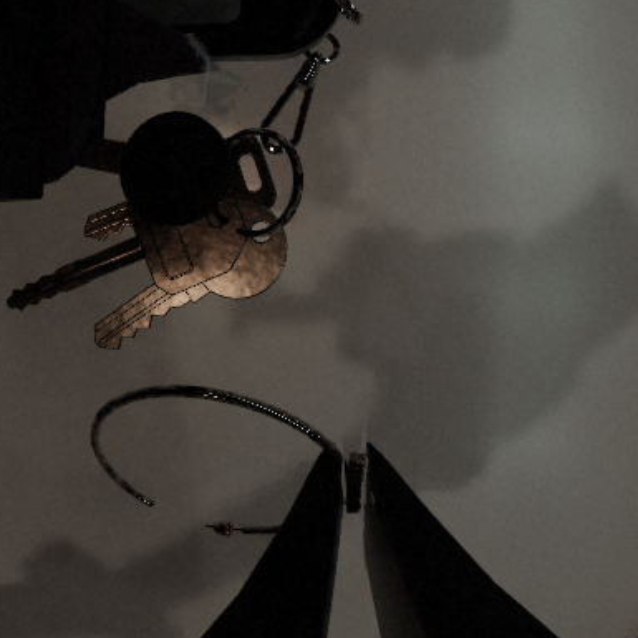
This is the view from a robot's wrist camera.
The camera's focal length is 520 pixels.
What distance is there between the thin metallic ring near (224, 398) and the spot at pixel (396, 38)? The thin metallic ring near (224, 398) and the spot at pixel (396, 38) sit about 18.8 cm from each other.
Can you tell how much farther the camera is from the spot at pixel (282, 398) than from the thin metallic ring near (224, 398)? From the camera, the spot at pixel (282, 398) is more distant than the thin metallic ring near (224, 398) by 17.7 cm.
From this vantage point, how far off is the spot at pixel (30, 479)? The z-distance from the camera to the spot at pixel (30, 479) is 27.9 cm.
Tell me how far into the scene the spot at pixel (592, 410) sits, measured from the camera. The image puts the spot at pixel (592, 410) at a depth of 26.8 cm.
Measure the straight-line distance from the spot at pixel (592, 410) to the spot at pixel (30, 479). The vector from the spot at pixel (592, 410) to the spot at pixel (30, 479) has a length of 33.6 cm.
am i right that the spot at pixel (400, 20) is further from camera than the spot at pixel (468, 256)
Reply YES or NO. NO
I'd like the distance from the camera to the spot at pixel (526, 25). The image puts the spot at pixel (526, 25) at a depth of 20.1 cm.
